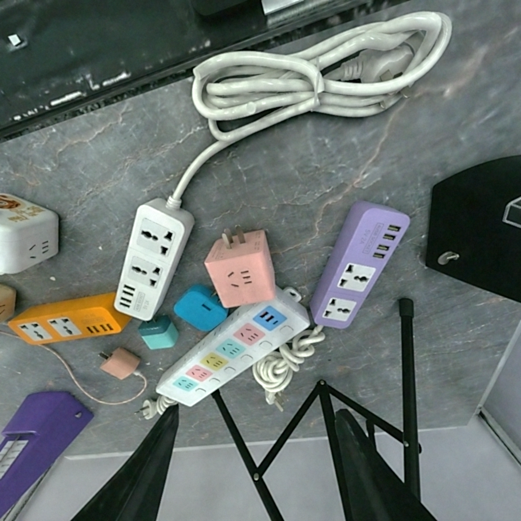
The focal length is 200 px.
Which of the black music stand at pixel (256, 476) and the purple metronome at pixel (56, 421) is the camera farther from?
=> The more distant is the purple metronome.
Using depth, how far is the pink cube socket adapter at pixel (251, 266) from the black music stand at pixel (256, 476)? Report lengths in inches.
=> approx 11.3 in
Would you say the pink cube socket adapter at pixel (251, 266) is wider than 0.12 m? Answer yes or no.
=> no
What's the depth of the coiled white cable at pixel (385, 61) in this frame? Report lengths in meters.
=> I'd estimate 0.141 m.
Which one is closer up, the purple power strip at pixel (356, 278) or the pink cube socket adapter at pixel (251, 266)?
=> Should be the pink cube socket adapter.
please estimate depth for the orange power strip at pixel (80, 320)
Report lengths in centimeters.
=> I'd estimate 27.2 cm.
